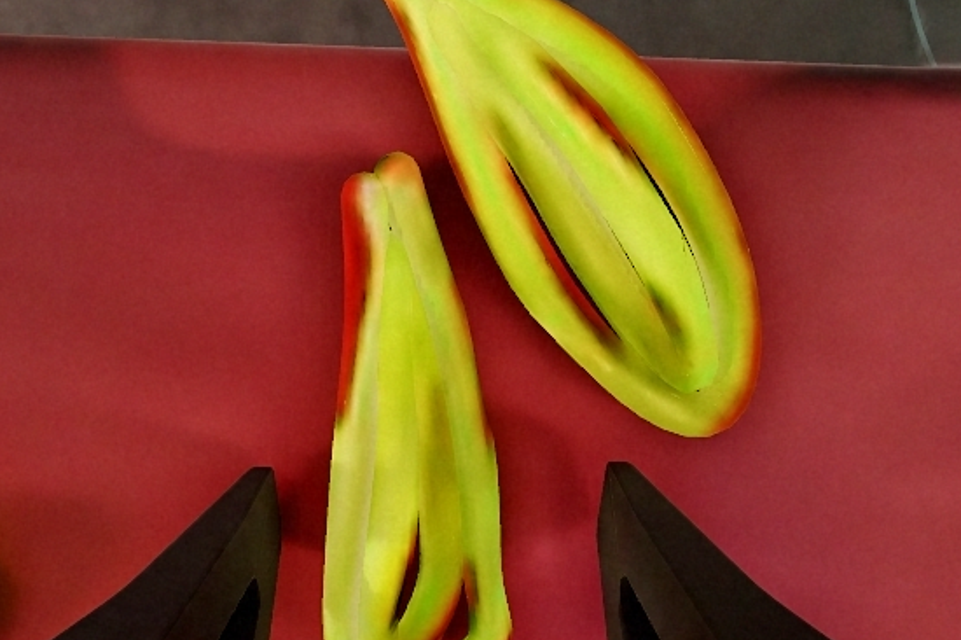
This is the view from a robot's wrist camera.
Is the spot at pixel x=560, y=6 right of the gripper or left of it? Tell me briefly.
Going by the photo, right.

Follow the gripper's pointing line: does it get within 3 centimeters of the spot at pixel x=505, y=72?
No

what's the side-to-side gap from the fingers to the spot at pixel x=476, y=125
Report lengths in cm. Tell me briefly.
Just about 0.4 centimeters to the right.

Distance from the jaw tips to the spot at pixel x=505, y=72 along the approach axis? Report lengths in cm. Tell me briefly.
1.0 centimeters more.

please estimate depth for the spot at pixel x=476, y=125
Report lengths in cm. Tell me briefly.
Its depth is about 9.5 centimeters.

